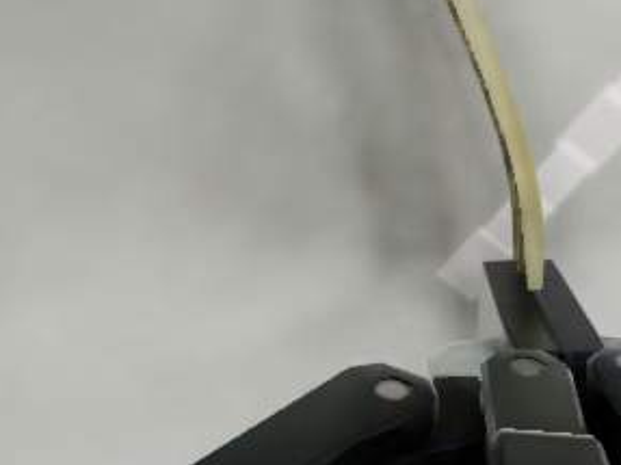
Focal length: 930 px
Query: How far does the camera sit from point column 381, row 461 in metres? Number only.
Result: 0.117
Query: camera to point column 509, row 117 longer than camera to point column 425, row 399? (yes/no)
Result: yes
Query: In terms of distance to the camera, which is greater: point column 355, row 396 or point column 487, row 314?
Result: point column 487, row 314
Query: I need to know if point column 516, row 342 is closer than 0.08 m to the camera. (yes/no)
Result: no
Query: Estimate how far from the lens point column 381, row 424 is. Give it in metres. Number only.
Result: 0.113
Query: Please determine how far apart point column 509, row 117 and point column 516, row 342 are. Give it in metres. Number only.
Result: 0.035
